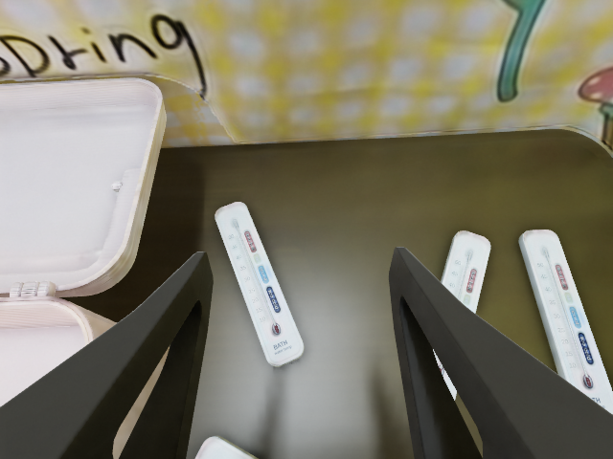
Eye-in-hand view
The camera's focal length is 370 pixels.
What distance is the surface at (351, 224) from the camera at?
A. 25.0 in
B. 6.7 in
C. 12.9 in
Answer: C.
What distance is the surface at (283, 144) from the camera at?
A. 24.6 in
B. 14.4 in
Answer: B.
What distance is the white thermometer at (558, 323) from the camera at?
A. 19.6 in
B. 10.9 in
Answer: B.
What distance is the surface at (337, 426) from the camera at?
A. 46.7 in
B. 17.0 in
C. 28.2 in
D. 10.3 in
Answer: D.
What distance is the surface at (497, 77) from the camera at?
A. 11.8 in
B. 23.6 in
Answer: A.
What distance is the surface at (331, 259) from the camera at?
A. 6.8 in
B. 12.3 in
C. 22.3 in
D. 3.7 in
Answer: B.
